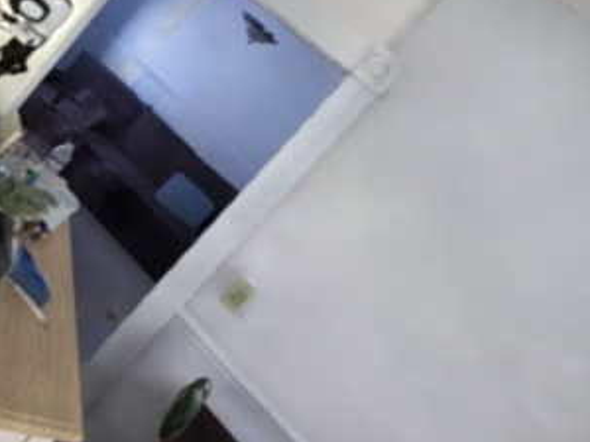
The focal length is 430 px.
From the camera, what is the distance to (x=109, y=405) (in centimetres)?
167.6

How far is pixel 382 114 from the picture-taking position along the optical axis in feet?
4.862

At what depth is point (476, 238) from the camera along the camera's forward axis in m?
1.515

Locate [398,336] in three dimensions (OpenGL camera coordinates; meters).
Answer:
(0.298, -0.333, -1.571)

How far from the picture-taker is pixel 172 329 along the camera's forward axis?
63.90 inches

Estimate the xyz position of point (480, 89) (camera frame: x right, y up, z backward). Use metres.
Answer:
(0.575, 0.444, -1.453)

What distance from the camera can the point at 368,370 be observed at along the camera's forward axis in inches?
62.64

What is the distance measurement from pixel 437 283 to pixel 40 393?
45.75 inches

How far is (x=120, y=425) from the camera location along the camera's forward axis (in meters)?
1.681

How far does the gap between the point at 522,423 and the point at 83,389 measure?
1437mm

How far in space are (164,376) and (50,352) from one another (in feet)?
2.222

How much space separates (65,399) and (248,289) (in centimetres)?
65.9

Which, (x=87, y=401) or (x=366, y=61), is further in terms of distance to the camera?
(x=87, y=401)

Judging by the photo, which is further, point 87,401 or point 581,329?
point 87,401

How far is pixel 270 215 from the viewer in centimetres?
155.0

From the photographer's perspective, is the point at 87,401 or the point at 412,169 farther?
the point at 87,401

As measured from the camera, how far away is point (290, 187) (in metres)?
1.513
